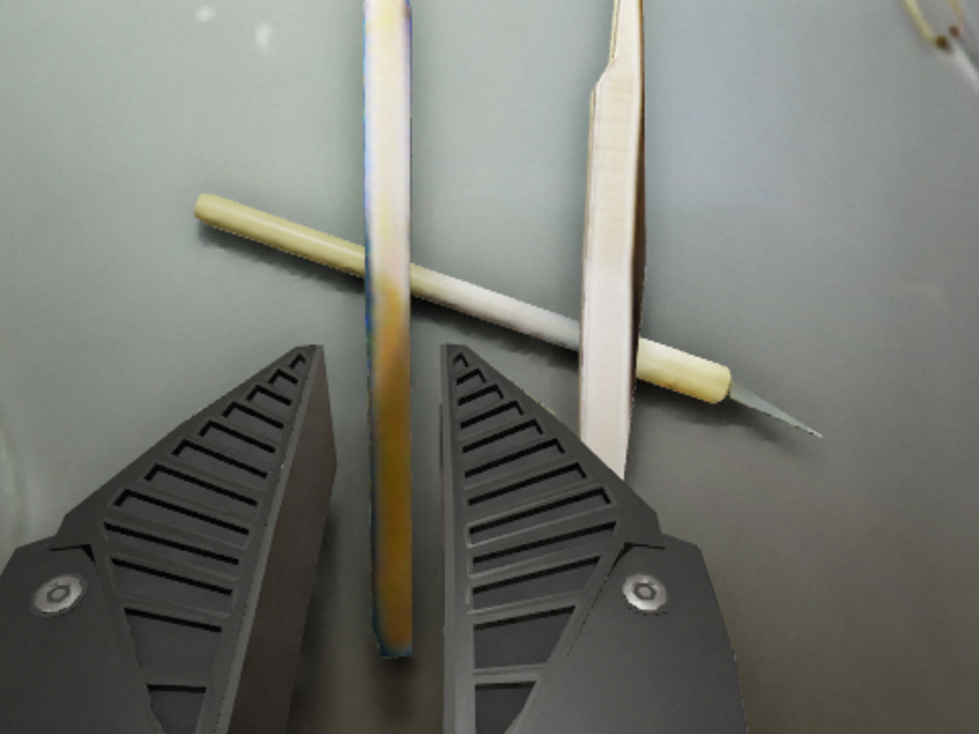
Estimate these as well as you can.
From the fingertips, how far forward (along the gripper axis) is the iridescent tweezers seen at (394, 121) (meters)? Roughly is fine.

0.04 m

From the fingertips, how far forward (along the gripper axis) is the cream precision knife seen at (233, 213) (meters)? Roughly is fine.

0.03 m

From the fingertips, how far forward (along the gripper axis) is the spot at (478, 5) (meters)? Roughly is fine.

0.06 m

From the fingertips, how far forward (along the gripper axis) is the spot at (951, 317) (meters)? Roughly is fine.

0.04 m

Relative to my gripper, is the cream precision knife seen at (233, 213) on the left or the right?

left

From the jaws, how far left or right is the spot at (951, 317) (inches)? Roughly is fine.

right: 5 in

